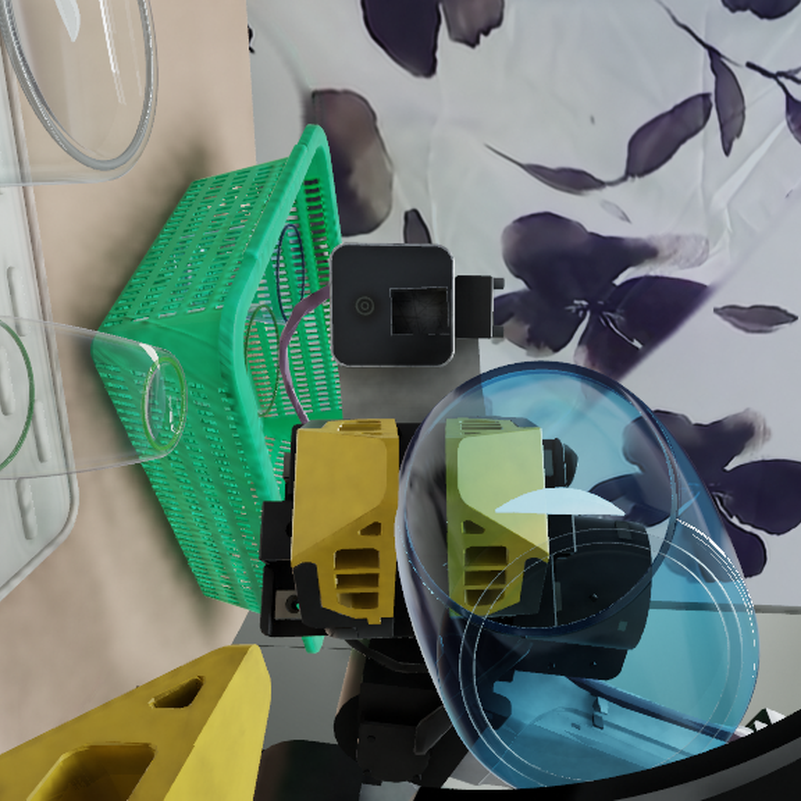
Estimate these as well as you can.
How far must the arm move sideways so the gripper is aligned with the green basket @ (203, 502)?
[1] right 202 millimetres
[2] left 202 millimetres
2
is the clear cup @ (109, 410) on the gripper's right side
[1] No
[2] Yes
1
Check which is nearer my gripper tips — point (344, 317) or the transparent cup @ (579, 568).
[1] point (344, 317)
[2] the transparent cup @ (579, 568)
2
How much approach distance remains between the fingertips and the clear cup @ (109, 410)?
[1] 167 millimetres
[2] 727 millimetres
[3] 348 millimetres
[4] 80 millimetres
1
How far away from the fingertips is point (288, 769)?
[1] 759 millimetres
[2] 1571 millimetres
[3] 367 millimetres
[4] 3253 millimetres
3
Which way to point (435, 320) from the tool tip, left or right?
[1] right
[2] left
2
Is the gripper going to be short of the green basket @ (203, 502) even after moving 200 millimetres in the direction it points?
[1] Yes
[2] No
1
